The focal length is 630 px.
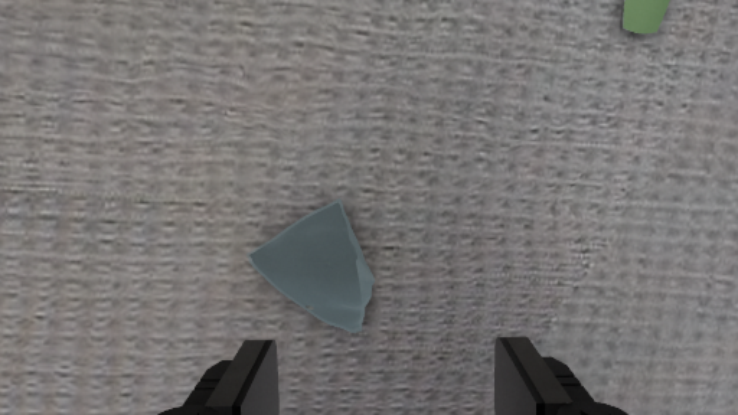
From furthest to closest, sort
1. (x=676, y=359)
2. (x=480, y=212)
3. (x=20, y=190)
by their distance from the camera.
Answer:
1. (x=676, y=359)
2. (x=480, y=212)
3. (x=20, y=190)

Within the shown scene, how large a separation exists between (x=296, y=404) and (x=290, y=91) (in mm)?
134

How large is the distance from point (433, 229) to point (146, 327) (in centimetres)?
12.7

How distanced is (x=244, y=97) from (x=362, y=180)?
5.9cm

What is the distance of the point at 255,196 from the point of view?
0.857 feet

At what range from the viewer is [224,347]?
26.6cm

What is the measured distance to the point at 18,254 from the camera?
0.249 metres

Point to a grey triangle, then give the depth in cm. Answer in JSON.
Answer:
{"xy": [322, 283], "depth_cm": 24.4}

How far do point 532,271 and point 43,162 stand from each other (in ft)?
0.685

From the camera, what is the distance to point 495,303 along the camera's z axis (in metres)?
0.282

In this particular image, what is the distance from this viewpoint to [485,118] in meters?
0.273

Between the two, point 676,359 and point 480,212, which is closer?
point 480,212

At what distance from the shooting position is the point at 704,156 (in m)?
0.291

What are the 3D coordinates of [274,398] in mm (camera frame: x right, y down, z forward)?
(-22, 44, 147)

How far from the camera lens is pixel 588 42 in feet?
0.904

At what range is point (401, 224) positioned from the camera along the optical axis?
0.892 ft

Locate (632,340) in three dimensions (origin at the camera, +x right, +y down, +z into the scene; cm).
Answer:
(12.3, 6.2, 29.4)

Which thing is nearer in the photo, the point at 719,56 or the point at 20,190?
the point at 20,190
